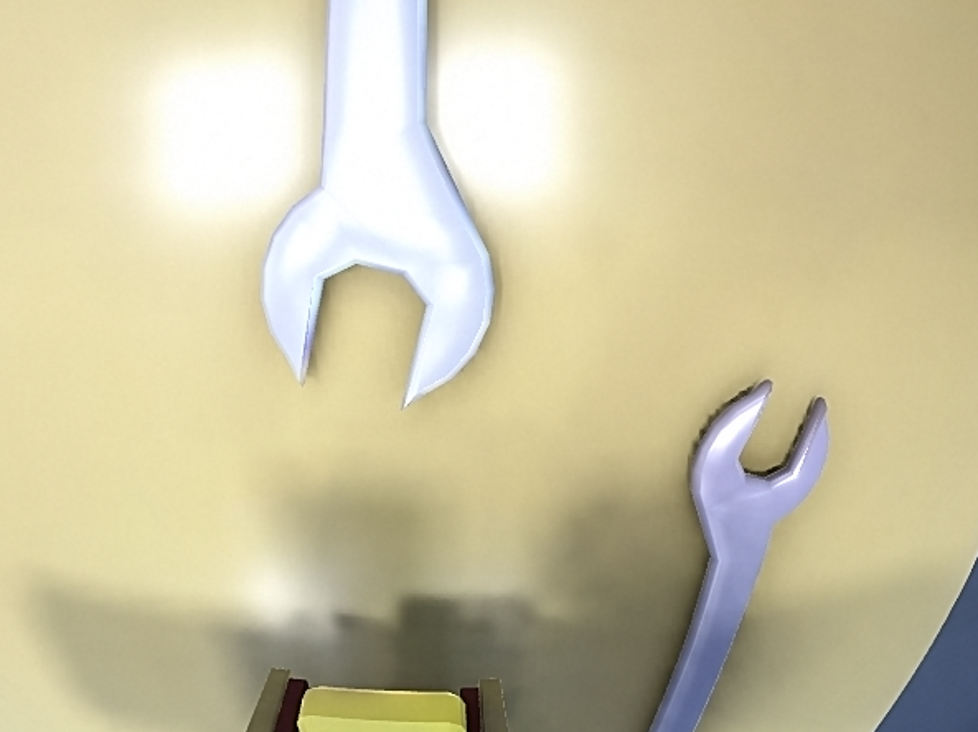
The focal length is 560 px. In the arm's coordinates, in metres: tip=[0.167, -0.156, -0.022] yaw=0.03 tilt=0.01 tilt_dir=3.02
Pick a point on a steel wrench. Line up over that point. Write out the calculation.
Steel wrench: pixel (383, 211)
Where the gripper would land: (395, 646)
Offset right in the image ≈ 0.002 m
Offset up in the image ≈ 0.084 m
Image right, in the arm's axes = (cos(yaw), sin(yaw)) = (cos(0.03), sin(0.03)) = (1.000, 0.030)
Image up, in the arm's axes = (-sin(yaw), cos(yaw)) = (-0.030, 1.000)
Move = offset right × image right + offset up × image up = 0.002 × (1.000, 0.030) + 0.084 × (-0.030, 1.000) = (-0.001, 0.084) m
Goal = tip + move = (0.167, -0.156) + (-0.001, 0.084) = (0.166, -0.072) m
Distance to move = √((-0.001)² + 0.084²) = 0.084 m
Already lined up (within 0.02 m)? 0.084 ≥ 0.02, so no
